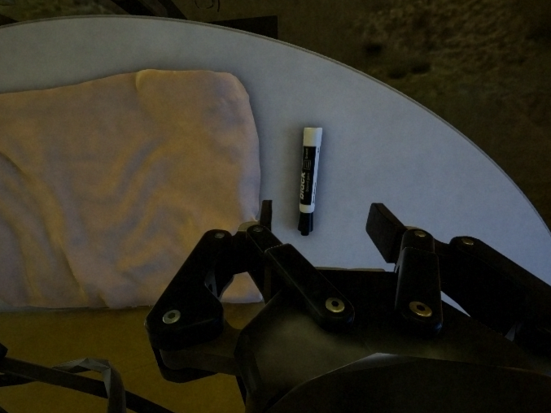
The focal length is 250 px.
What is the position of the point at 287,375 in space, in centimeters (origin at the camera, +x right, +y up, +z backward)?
(0.3, -4.3, -6.0)

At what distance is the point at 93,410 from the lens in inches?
8.39

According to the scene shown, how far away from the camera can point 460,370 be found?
0.125 feet

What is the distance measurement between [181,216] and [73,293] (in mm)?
212

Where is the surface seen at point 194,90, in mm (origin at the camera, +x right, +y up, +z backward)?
(-75, 105, -225)

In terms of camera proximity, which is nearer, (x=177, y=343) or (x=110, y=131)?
(x=177, y=343)

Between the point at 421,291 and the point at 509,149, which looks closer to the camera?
the point at 421,291

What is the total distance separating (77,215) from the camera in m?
0.290

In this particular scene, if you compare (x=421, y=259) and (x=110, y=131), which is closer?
(x=421, y=259)

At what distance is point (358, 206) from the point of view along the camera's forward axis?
299 millimetres

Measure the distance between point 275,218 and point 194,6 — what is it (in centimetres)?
89.3

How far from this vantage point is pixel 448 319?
3.11 inches

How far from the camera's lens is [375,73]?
904 mm

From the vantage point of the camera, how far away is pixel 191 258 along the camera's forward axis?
0.097m

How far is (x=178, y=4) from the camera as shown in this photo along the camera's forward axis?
2.699 ft

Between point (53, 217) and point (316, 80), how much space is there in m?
0.347

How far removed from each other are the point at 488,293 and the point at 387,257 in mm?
44
